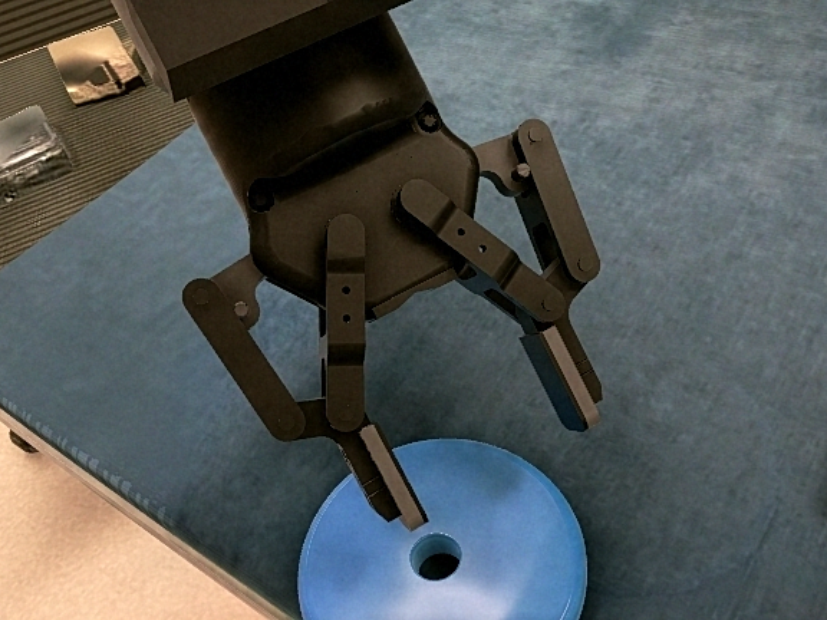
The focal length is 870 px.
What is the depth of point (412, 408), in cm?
38.8
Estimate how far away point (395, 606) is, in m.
0.309
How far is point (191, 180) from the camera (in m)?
0.543
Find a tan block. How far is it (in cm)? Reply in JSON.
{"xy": [104, 53], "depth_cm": 123.9}
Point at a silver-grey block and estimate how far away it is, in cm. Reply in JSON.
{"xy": [0, 152], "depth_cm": 108.4}
